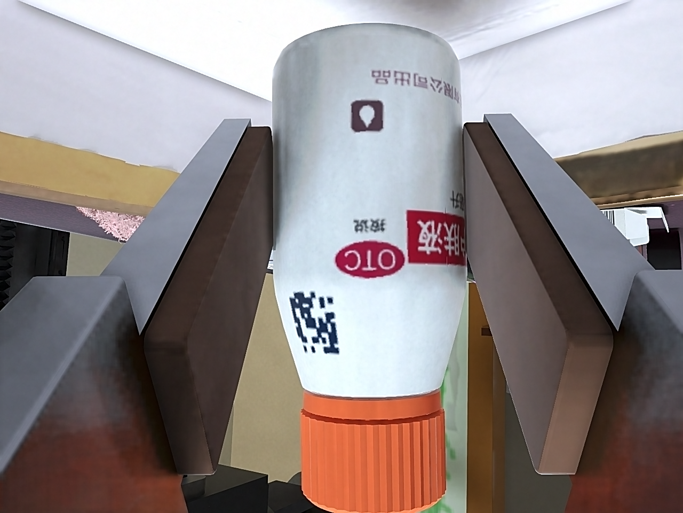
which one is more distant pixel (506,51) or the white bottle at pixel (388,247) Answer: Of the two, pixel (506,51) and the white bottle at pixel (388,247), the farther is pixel (506,51).
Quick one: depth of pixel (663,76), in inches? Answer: In camera coordinates, pixel (663,76) has a depth of 4.2 inches.
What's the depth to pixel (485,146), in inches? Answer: From the viewpoint of this photo, pixel (485,146) is 2.7 inches away.
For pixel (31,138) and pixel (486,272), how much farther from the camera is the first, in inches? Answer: The difference in camera distance, pixel (31,138) minus pixel (486,272), is 2.3 inches.
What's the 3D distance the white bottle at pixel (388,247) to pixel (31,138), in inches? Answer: The distance of the white bottle at pixel (388,247) from pixel (31,138) is about 3.7 inches.
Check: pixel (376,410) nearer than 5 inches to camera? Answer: yes
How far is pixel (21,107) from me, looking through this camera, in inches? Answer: Relative to the camera, pixel (21,107) sits at a depth of 4.8 inches.
